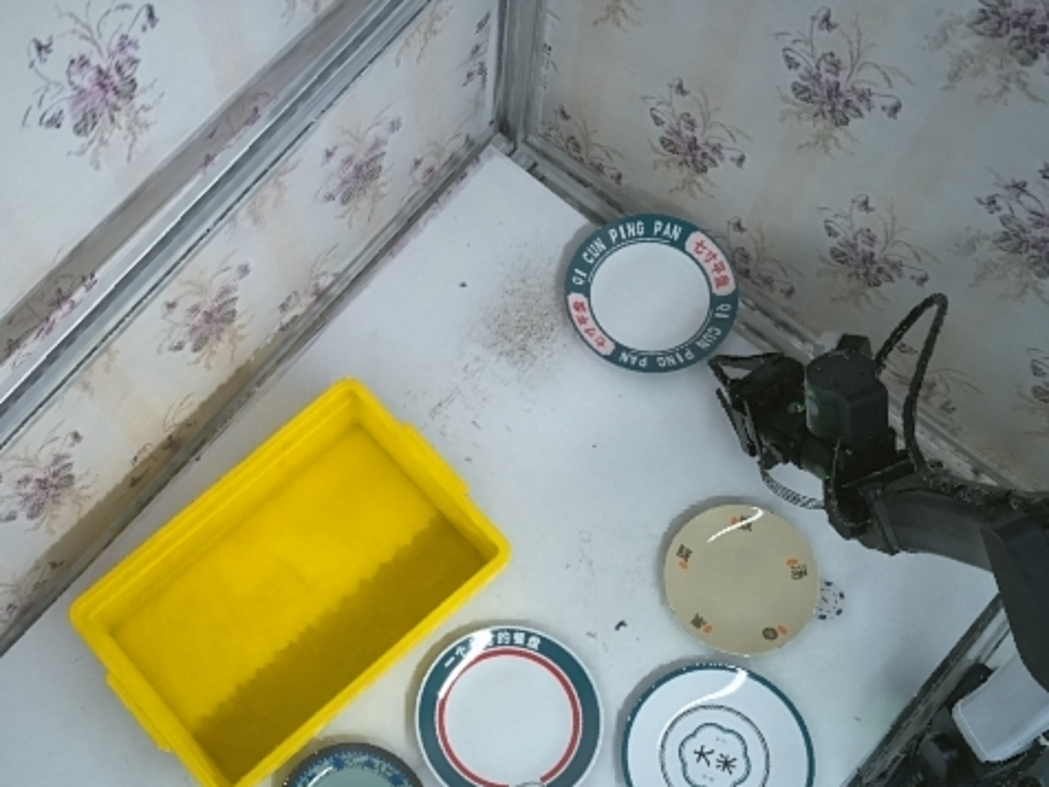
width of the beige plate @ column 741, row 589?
about 0.5 ft
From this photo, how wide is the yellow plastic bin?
about 0.8 ft
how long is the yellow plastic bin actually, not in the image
about 1.2 ft
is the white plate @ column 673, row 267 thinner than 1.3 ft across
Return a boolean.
true
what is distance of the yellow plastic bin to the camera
about 4.4 ft
